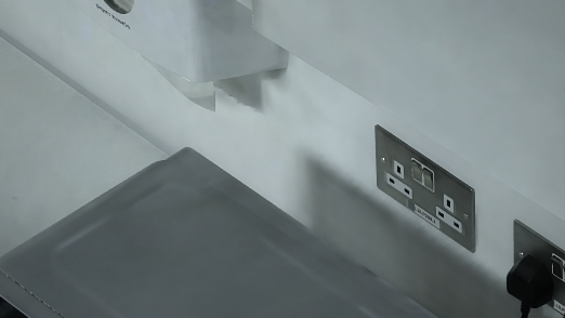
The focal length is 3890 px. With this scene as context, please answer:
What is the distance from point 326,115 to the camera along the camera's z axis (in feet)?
13.45

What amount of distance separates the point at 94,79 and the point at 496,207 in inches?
27.17

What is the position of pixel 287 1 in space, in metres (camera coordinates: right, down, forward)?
(0.004, -0.140, 3.466)

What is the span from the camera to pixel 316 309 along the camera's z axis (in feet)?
12.49

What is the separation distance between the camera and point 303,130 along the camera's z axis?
13.615ft

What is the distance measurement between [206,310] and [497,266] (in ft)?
1.12

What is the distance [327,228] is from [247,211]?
0.971ft

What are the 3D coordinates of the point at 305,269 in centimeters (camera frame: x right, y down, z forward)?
(2.3, 11.0, 385.1)

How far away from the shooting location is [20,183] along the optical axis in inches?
171.82

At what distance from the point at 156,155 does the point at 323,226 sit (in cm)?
26.9

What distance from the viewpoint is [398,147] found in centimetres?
401.4

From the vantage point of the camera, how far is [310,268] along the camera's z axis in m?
3.85

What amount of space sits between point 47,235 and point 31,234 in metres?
0.39

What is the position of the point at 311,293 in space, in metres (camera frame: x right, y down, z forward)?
(0.028, 0.132, 3.824)

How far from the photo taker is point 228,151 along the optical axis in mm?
4294

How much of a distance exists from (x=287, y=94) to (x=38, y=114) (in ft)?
1.39

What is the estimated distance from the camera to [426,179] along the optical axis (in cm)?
399.7

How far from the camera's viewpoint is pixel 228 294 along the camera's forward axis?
150.71 inches
